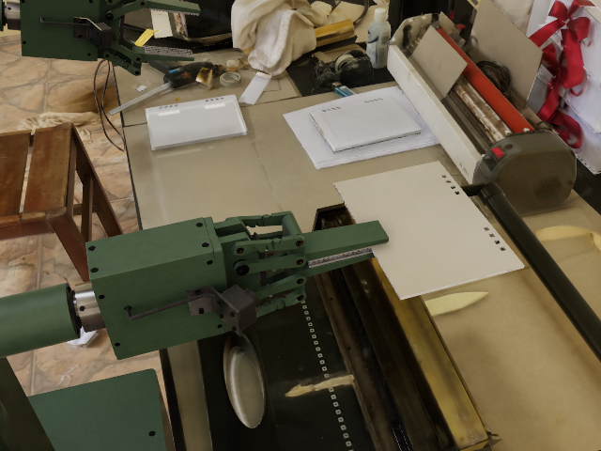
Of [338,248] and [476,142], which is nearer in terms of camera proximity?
[338,248]

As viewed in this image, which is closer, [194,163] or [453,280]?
[453,280]

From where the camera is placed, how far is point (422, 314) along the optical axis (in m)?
0.600

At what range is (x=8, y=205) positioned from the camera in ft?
4.808

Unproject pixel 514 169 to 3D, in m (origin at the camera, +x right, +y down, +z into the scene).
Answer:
(0.274, -0.072, 0.821)

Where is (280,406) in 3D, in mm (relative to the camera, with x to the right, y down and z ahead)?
(-20, 176, 623)

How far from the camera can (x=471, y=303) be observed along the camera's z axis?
29.60 inches

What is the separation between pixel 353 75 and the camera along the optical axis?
1.135 m

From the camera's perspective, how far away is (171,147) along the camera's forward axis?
1001 millimetres

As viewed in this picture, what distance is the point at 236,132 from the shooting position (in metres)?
1.018

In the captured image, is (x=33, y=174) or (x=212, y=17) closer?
(x=212, y=17)

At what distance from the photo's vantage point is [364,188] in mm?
578

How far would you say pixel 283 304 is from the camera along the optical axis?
524mm

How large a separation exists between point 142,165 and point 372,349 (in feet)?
1.638

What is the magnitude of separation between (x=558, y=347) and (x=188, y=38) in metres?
0.850

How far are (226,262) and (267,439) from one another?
0.687ft

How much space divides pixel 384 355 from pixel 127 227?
159.9cm
